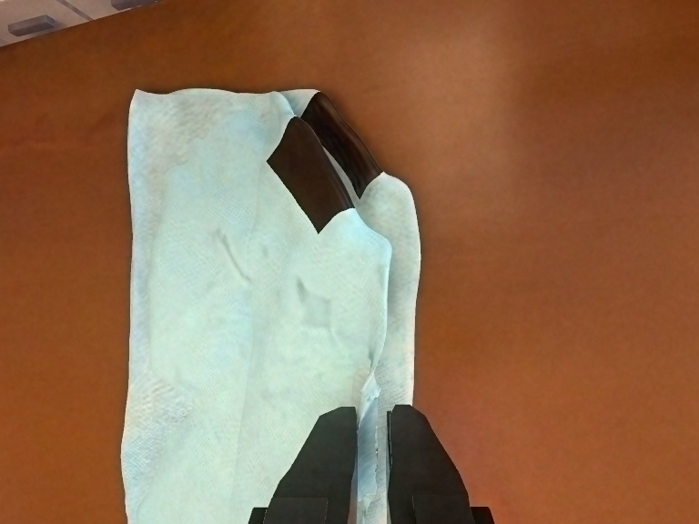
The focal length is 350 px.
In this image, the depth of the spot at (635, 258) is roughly 12.9 centimetres.
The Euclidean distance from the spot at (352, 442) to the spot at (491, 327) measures 8.1 centimetres.
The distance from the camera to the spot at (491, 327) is 14.4 centimetres.
